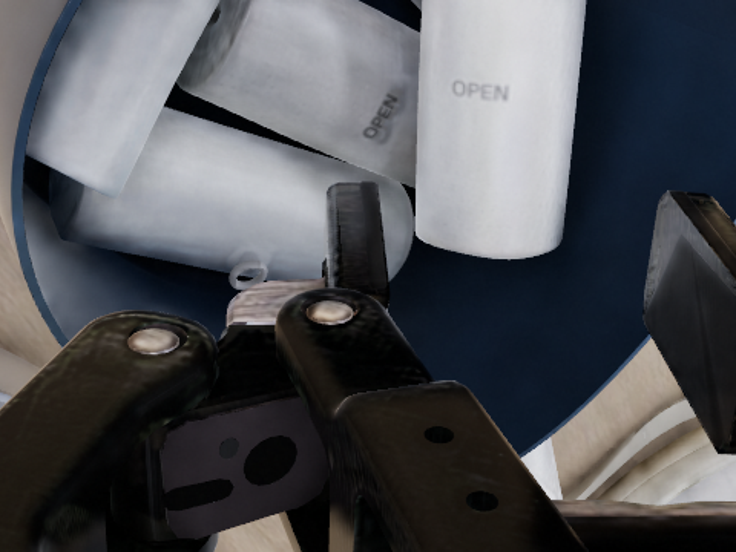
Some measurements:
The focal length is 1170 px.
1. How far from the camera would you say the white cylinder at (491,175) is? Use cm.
23.9
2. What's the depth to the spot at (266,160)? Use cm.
26.0
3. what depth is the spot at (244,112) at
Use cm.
25.0
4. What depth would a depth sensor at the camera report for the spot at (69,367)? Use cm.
11.2
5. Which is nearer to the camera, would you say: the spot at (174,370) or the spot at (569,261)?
spot at (174,370)
